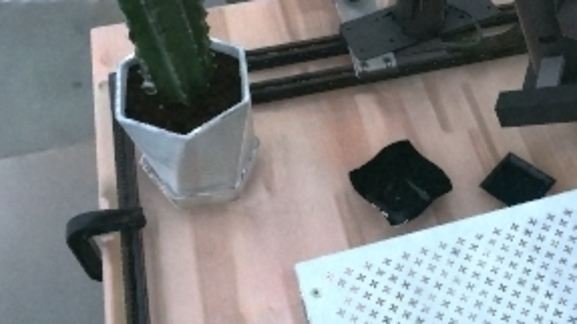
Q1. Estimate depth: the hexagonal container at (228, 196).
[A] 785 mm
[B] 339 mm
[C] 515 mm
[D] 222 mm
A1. A

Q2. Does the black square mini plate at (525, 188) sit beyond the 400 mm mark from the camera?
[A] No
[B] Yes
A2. B

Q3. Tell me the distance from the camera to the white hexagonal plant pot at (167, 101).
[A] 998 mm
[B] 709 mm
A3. B

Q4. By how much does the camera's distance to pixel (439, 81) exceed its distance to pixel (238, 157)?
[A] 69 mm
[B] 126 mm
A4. B

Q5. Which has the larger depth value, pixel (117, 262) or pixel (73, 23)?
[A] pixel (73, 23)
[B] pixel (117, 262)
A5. A

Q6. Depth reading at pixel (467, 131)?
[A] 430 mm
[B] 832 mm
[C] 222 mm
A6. B

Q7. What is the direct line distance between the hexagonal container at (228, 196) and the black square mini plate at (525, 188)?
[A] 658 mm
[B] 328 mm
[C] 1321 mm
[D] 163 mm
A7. B

